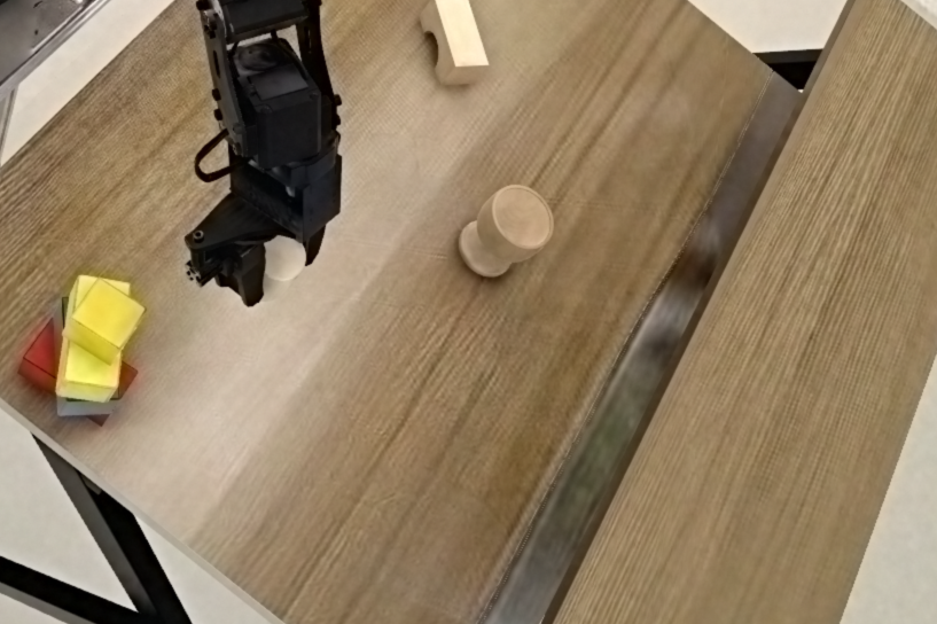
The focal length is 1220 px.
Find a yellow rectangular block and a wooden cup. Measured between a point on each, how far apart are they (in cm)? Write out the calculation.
Yellow rectangular block: pixel (90, 371), depth ≈ 64.0 cm
Wooden cup: pixel (505, 226), depth ≈ 84.9 cm
Gap across the image ≈ 25.7 cm
Depth gap = 84.9 − 64.0 = 20.9 cm
Straight-line distance = √(gap across the image² + depth gap²) = √(25.7² + 20.9²) = 33.1 cm
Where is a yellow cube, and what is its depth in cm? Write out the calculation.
Location: (94, 319)
Opposite edges: (84, 350), (123, 292)
Size in pixels = √((123 − 84)² + (350 − 292)²) = 70 px
Actual size ≈ 3.8 cm
Distance = focal length × actual size ÷ size in pixels = 1220 × 3.8 ÷ 70 = 66.2 cm
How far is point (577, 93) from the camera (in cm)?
96.2
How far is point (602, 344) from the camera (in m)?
0.870
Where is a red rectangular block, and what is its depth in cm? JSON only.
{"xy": [44, 353], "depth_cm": 69.5}
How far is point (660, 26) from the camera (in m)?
1.026
